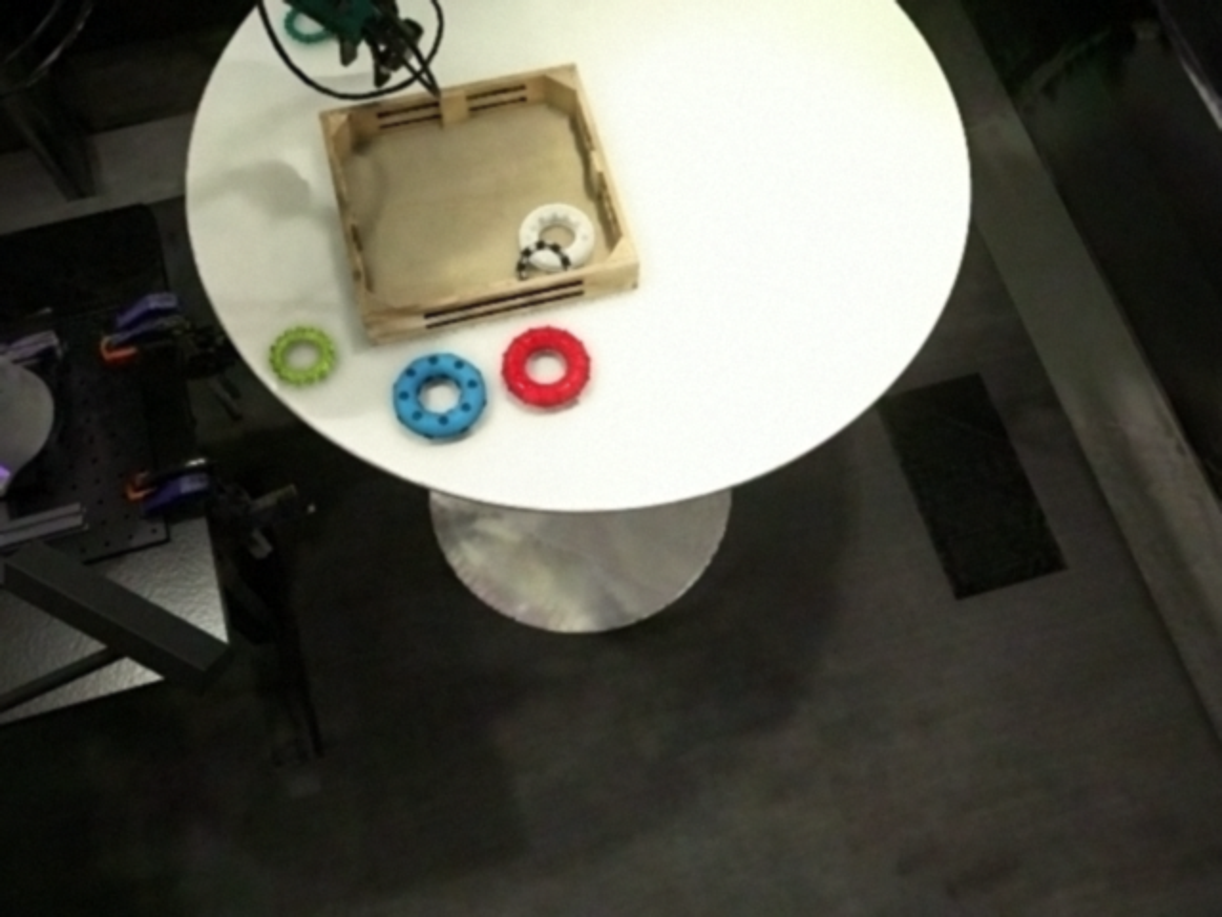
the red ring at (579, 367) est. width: 0.1 meters
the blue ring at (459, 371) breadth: 0.1 meters
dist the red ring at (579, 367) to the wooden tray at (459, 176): 0.3 meters
